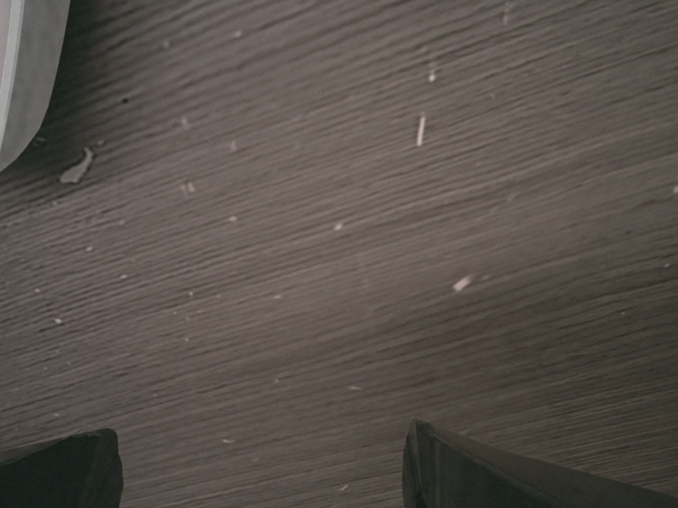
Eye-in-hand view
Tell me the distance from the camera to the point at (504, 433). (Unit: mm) 258
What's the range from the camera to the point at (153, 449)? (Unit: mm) 277
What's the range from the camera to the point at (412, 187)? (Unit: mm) 207
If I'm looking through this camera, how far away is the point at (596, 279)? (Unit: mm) 219
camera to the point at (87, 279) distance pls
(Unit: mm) 235
